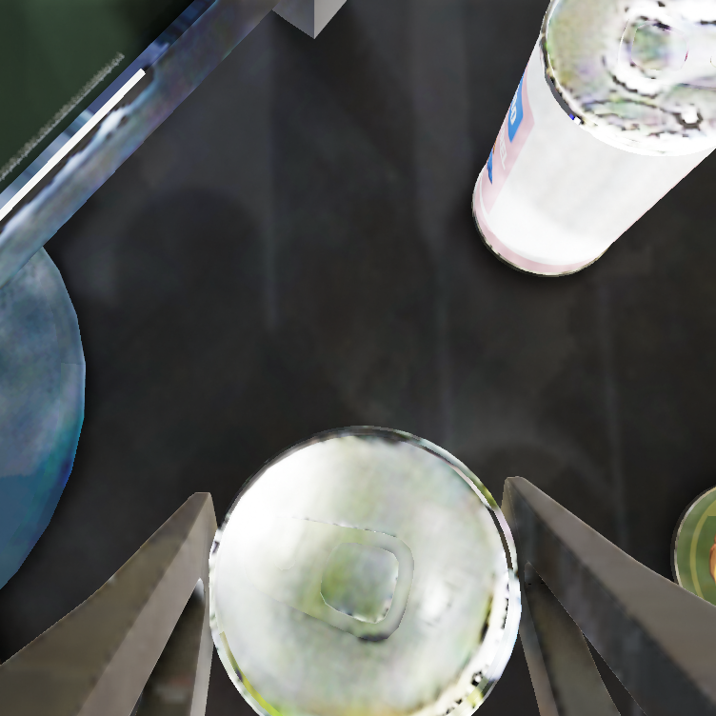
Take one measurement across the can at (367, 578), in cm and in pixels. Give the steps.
Real size ~ 5.3 cm
Opposite edges: (209, 578), (518, 578)
Size in the image = 518 - 209 = 309 px
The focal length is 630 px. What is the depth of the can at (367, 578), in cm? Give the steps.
Depth = focal length * real size / size in the image = 630 * 5.3 / 309 = 10.8 cm
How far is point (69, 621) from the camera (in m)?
0.07
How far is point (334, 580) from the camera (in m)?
0.11
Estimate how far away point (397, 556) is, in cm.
10.8
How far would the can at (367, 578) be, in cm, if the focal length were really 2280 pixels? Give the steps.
Depth = focal length * real size / size in the image = 2280 * 5.3 / 309 = 39.1 cm
